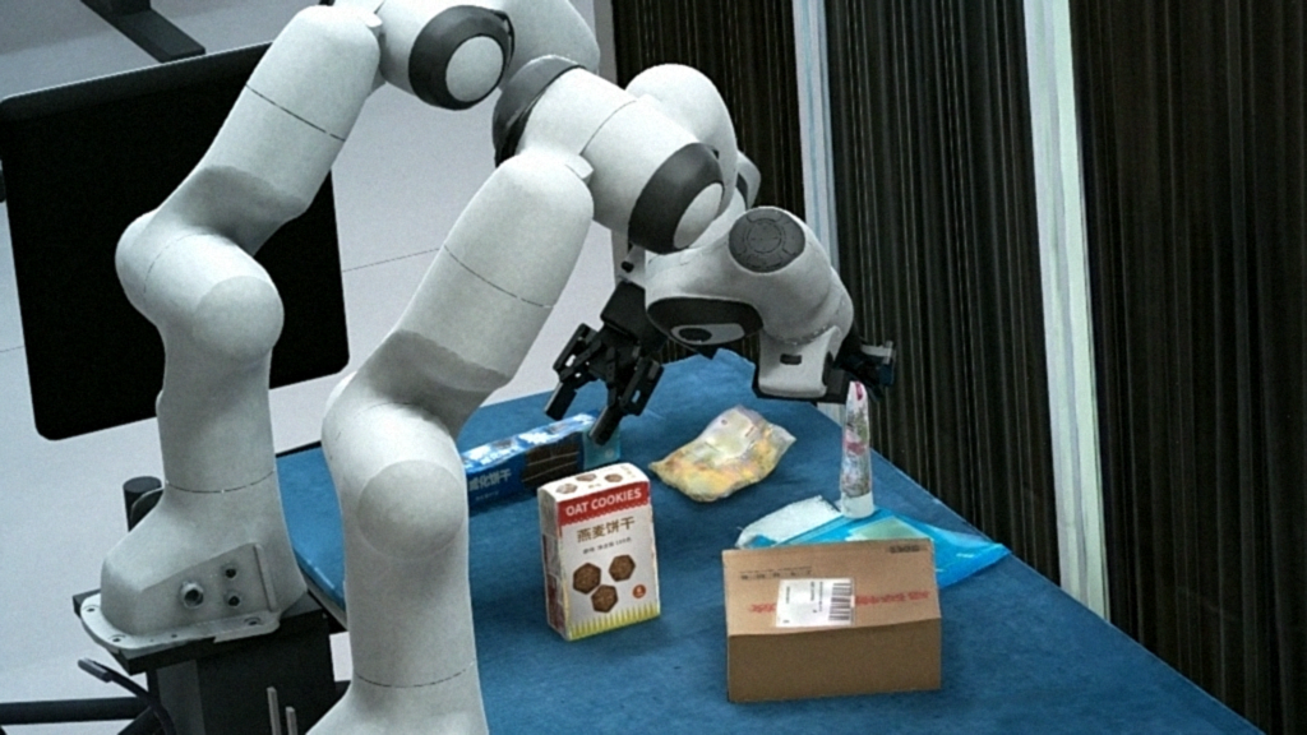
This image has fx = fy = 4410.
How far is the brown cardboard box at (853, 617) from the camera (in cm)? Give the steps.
Actual size ≈ 20.0 cm
Opposite edges: (726, 626), (940, 611)
Apparent size = sqrt((940 - 726)^2 + (626 - 611)^2) = 215 px
Distance = focal length * actual size / apparent size = 4410 * 20.0 / 215 = 410.2 cm
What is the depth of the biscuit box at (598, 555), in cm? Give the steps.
Actual size ≈ 15.9 cm
Opposite edges: (592, 470), (605, 631)
Apparent size = sqrt((605 - 592)^2 + (631 - 470)^2) = 162 px
Distance = focal length * actual size / apparent size = 4410 * 15.9 / 162 = 432.8 cm
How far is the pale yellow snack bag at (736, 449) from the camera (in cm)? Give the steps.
Actual size ≈ 12.4 cm
Opposite edges: (680, 489), (773, 424)
Apparent size = sqrt((773 - 680)^2 + (489 - 424)^2) = 113 px
Distance = focal length * actual size / apparent size = 4410 * 12.4 / 113 = 483.9 cm
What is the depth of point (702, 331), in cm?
418.9
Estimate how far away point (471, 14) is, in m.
4.23
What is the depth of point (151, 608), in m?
4.30
